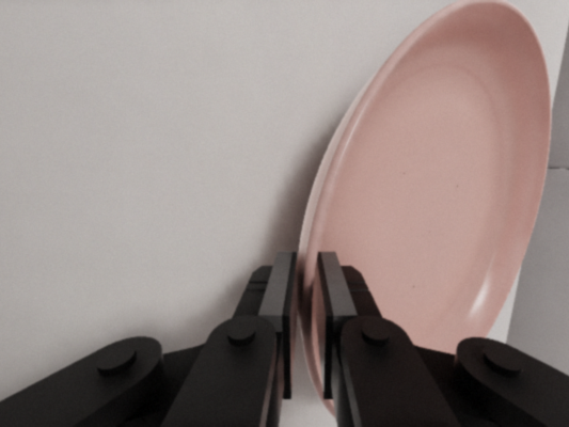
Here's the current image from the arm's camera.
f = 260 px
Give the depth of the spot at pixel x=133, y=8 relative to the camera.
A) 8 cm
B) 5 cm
A

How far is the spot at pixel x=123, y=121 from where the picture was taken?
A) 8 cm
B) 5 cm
A

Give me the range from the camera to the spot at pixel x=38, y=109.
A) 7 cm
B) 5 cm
A

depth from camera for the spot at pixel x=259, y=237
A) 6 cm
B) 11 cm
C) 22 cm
B

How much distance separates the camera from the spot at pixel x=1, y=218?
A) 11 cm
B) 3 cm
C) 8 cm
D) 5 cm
C

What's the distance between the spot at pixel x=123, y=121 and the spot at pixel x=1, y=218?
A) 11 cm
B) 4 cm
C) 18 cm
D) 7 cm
B

